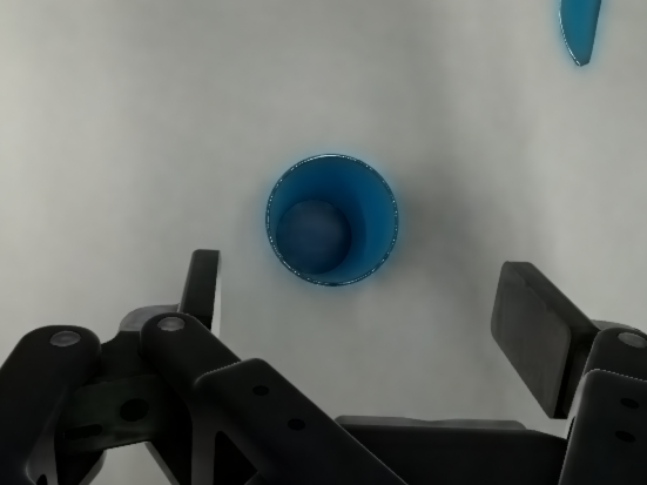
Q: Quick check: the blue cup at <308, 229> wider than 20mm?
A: Yes.
